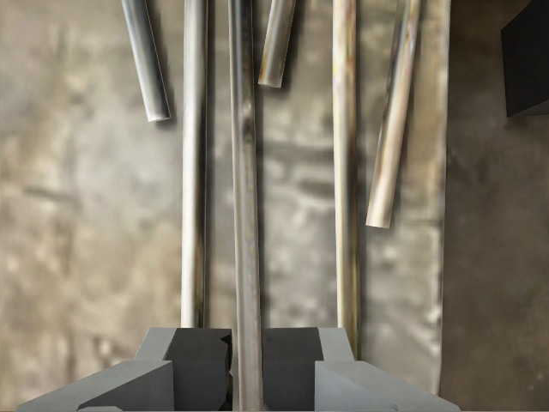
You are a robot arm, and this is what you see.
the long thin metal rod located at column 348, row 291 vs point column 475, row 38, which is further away Point column 475, row 38.
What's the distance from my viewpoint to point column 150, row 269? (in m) The depth is 0.171 metres.
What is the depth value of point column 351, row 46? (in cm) Roughly 15.9 centimetres.
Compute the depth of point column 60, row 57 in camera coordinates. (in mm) It's about 172 millimetres away.
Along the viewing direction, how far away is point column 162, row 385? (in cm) Close to 9.8 centimetres.
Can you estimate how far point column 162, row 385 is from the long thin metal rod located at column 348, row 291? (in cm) Straight line: 7.0 centimetres.
